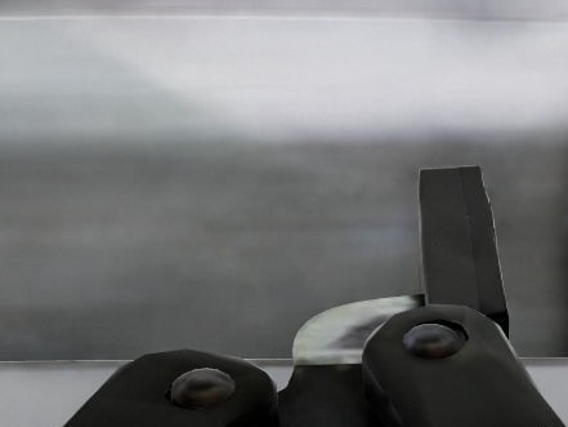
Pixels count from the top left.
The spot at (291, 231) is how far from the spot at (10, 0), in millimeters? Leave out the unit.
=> 48
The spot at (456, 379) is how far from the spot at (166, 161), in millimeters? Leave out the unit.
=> 99
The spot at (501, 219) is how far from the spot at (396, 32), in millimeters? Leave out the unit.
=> 33
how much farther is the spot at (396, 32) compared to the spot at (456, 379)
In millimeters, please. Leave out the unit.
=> 80
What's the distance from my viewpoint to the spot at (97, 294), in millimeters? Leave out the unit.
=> 215
